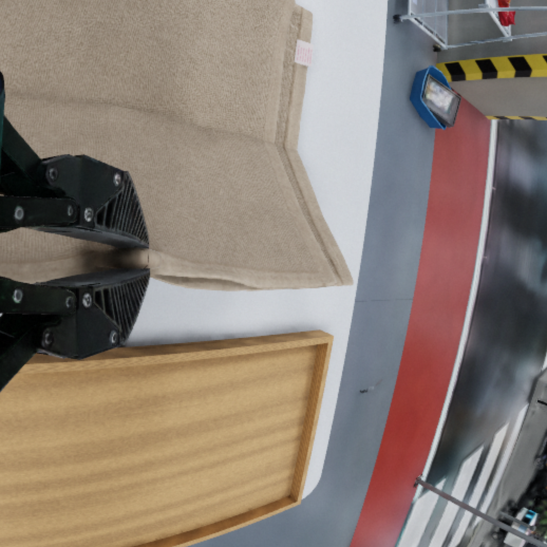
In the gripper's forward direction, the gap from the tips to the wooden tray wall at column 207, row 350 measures 17.3 cm.
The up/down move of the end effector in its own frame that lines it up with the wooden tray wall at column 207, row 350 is 8.3 cm down.
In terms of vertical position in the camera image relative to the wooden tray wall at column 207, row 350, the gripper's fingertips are further up.
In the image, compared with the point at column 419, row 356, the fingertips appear higher.
